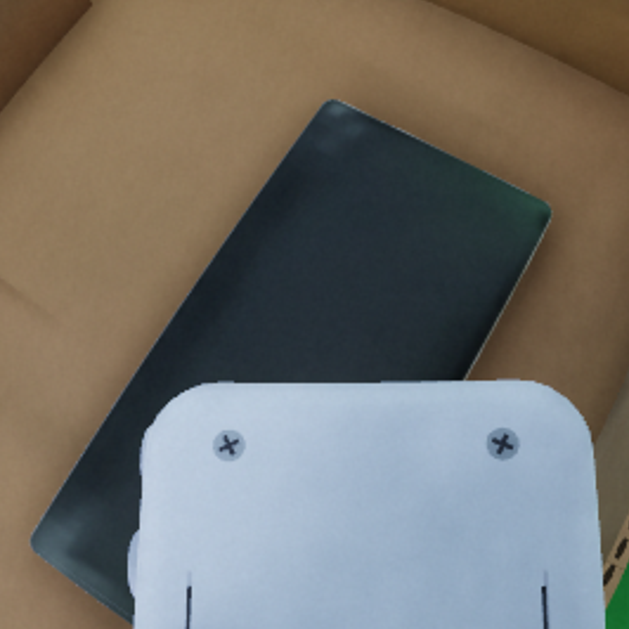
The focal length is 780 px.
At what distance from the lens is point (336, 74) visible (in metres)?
0.26

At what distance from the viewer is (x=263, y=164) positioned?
25.3cm

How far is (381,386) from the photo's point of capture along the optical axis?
10.9 cm

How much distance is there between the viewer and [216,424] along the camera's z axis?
4.22 inches

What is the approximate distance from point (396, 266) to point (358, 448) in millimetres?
118

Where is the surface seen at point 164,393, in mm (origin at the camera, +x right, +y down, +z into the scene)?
(-41, 22, 211)

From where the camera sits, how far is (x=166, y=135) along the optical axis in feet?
0.85

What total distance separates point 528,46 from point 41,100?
179 millimetres

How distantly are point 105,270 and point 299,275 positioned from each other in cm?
6.9

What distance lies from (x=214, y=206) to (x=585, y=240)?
0.12m

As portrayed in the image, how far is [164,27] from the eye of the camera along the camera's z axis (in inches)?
10.74

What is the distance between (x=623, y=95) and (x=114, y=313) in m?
0.19

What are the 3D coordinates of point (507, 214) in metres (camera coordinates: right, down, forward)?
(0.055, -0.029, 0.218)

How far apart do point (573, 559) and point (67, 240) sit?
20.1cm

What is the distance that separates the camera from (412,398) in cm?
10.6

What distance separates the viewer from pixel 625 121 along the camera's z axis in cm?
24.7

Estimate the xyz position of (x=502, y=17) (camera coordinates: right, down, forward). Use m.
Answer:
(0.065, -0.104, 0.255)

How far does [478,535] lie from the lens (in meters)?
0.10
